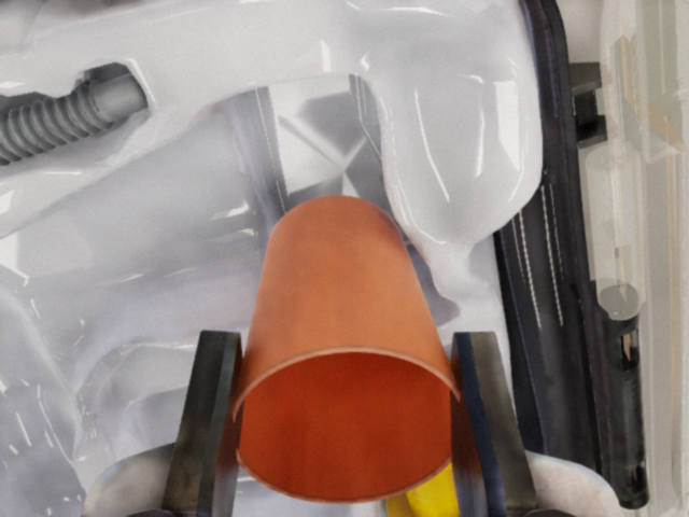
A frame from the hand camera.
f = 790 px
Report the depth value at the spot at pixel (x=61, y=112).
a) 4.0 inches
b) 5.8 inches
b
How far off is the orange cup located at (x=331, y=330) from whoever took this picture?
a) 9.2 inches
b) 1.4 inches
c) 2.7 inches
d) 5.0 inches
d
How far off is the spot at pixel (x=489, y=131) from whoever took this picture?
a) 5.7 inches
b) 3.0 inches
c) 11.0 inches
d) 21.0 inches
a
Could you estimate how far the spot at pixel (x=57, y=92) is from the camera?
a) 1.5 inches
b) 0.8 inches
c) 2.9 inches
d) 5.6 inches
d
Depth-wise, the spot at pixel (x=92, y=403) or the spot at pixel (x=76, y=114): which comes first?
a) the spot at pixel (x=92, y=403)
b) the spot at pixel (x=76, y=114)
b
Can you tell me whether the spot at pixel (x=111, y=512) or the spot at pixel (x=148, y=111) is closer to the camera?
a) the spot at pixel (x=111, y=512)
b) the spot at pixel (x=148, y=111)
a
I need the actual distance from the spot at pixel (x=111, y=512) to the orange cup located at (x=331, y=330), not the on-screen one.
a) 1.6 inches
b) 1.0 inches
a
